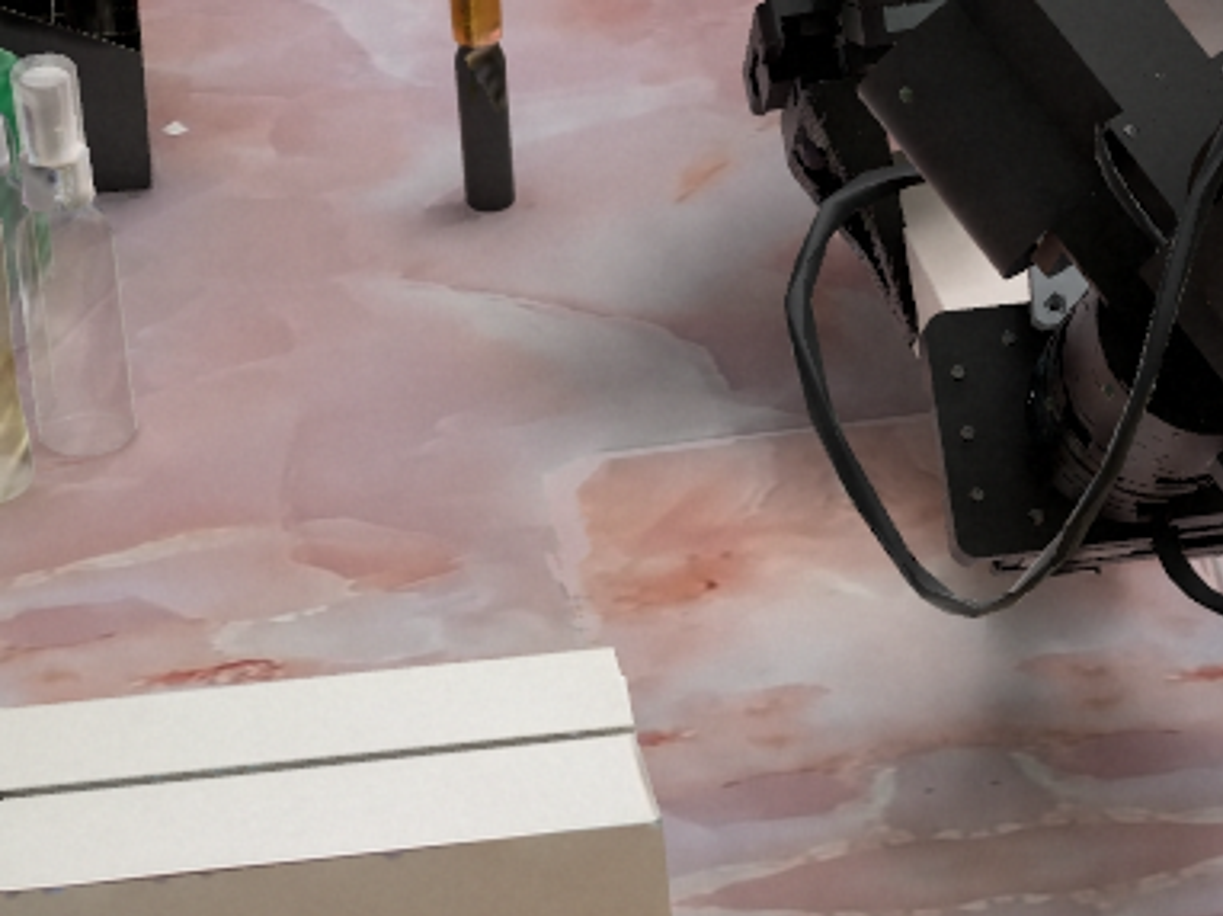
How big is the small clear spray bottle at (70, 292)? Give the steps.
Real size ≈ 12.3 cm
Opposite edges: (41, 55), (91, 454)
Size in pixels = sqrt((91 - 41)^2 + (454 - 55)^2) = 402 px
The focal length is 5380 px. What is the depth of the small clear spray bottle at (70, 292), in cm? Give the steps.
Distance from the camera = focal length * real size / size in pixels = 5380 * 12.3 / 402 = 164.6 cm
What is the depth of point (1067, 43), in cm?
126.1
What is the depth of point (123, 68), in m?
1.74
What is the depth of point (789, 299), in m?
1.36
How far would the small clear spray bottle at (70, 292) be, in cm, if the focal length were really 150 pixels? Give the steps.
Distance from the camera = focal length * real size / size in pixels = 150 * 12.3 / 402 = 4.6 cm
